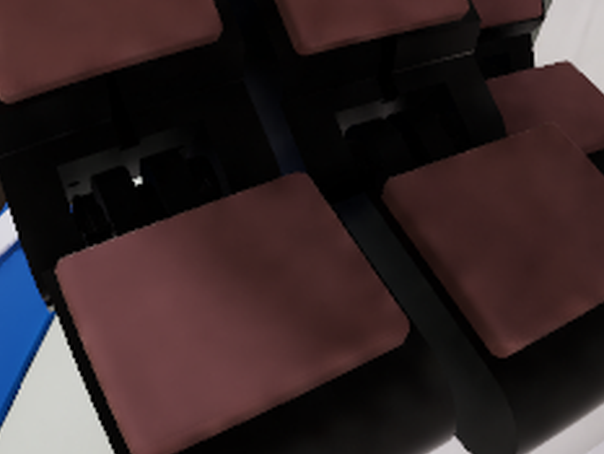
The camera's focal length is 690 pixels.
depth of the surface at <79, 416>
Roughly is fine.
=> It's about 0.36 m away.
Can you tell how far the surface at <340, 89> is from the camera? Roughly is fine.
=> 0.08 m.
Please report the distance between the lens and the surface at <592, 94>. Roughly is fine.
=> I'd say 0.10 m.
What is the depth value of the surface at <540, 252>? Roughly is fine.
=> 0.06 m from the camera.
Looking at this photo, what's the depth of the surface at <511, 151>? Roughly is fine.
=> Its depth is about 0.07 m.
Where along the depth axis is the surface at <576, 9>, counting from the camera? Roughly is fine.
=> Its depth is about 0.26 m.
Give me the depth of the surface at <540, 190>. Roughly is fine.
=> Around 0.07 m.
